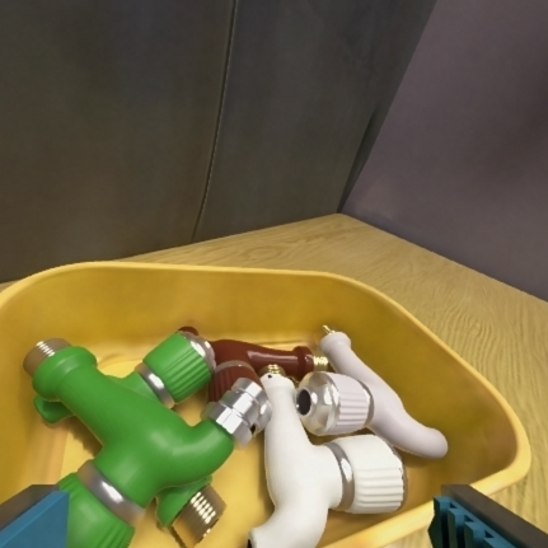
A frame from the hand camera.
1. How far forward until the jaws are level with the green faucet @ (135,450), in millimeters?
42 mm
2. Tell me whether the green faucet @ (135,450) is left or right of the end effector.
left
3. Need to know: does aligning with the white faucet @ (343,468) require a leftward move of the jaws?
no
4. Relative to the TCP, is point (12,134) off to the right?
no
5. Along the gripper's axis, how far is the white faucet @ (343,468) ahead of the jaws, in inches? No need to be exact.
3 in
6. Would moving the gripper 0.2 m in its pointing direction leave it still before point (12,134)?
no
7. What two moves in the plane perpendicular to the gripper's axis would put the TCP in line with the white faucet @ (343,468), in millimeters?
right 44 mm; down 17 mm
